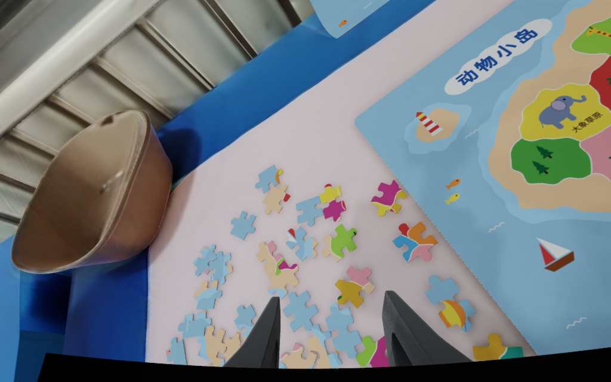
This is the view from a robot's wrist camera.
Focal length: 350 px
Is it pixel [182, 54] or pixel [424, 120] that's closer to the camera?

pixel [424, 120]

Is it pixel [402, 119] or the brown basin seen at [116, 194] that's closer to the camera?

pixel [402, 119]

Is it pixel [13, 89] or pixel [595, 335] that's closer to the camera?

pixel [595, 335]

Is it pixel [74, 215] or pixel [326, 338] that's closer to the camera?

pixel [326, 338]

How distant is pixel [182, 54] from pixel [326, 338], in millimeters?

415

Could you work out the distance between pixel [74, 215] and the brown basin seen at [116, 194], in millimeters?

64

